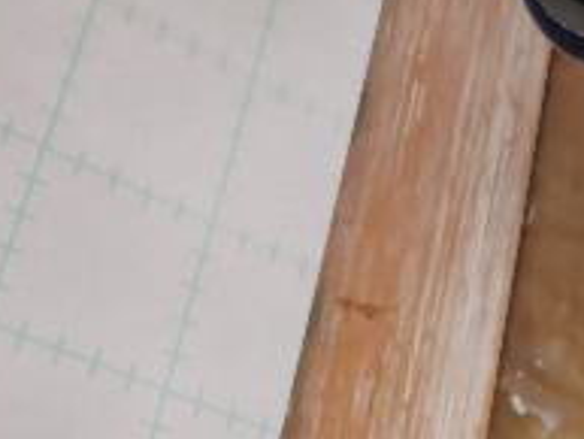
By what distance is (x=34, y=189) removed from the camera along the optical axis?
13.90 inches

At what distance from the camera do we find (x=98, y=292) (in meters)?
0.35

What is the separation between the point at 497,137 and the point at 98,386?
0.17 m

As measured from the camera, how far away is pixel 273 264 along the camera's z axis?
382mm

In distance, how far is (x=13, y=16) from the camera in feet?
1.20

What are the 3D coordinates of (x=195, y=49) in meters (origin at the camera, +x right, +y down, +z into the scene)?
(-0.027, -0.048, 0.391)

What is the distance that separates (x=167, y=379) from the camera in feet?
1.17

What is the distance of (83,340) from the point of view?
34.7 centimetres

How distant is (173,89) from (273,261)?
2.16 inches

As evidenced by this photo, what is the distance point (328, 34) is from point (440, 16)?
0.05m

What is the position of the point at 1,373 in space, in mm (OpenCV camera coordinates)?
(-69, 37, 334)

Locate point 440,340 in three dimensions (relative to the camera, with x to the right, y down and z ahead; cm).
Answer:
(4.5, 3.7, 41.2)

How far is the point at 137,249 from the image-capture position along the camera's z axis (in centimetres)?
36.2

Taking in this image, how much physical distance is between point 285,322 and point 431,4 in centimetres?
13.3

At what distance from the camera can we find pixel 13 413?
33.3cm

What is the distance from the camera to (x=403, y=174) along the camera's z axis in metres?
0.42
